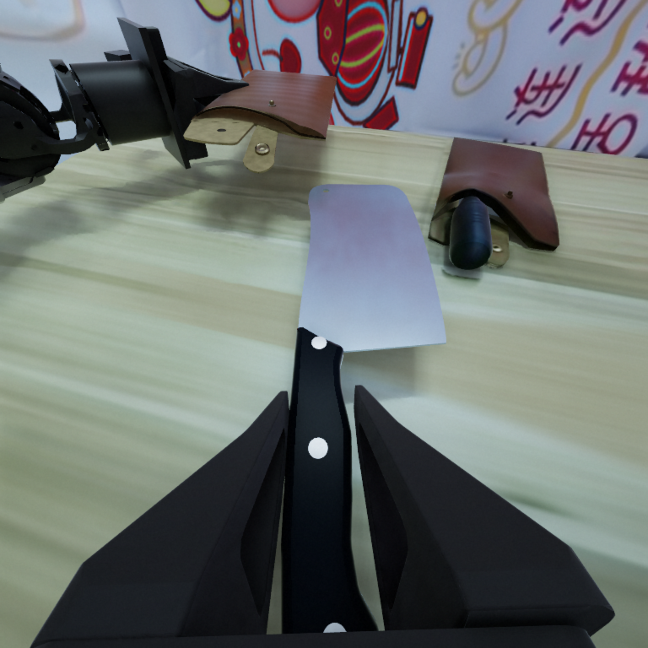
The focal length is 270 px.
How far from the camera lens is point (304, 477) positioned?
3.74 inches

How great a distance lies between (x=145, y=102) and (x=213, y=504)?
1.077 feet

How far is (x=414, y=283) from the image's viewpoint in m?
0.168

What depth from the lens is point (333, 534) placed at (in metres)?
0.086

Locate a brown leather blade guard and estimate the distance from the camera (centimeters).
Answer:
(299, 95), 27.4 centimeters

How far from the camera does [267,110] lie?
0.235m

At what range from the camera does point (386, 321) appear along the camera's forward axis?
14.9 centimetres

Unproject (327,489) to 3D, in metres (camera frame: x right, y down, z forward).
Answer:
(0.001, 0.058, 0.093)

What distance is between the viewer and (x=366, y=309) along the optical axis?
154mm

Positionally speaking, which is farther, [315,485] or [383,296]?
[383,296]

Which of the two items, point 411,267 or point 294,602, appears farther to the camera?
point 411,267

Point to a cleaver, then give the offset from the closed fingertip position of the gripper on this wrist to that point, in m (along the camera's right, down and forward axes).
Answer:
(391, 294), offset (0.042, -0.050, 0.049)

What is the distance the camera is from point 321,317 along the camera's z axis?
0.491 feet

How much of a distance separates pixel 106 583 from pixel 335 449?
74 mm

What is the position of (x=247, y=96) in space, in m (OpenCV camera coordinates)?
(-0.074, -0.221, 0.259)

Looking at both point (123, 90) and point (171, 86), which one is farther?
point (171, 86)

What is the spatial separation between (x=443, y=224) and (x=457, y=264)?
0.064 meters

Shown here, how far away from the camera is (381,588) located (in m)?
0.074

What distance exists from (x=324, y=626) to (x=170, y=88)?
40.9cm
